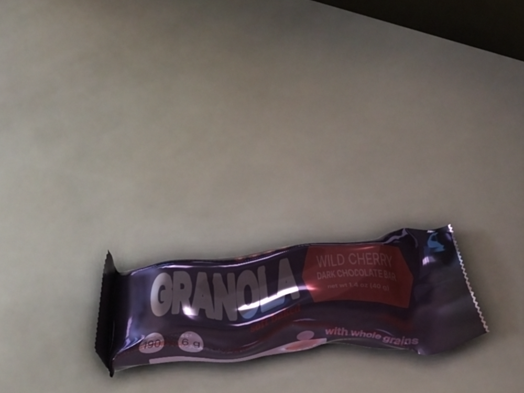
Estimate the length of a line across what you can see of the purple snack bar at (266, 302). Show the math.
True size ≈ 14.4 cm
Edge pixels: (98, 315), (471, 287)
Apparent size = √((471 - 98)² + (315 - 287)²) = 374 px
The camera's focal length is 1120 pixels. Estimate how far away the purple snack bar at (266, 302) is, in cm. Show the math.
Distance from the camera = focal length × true size / apparent size = 1120 × 14.4 / 374 = 43.1 cm
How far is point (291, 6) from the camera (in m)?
0.53
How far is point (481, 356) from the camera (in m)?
0.43
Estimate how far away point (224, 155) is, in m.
0.49
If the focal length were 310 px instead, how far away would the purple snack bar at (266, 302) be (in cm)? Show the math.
Distance from the camera = focal length × true size / apparent size = 310 × 14.4 / 374 = 11.9 cm
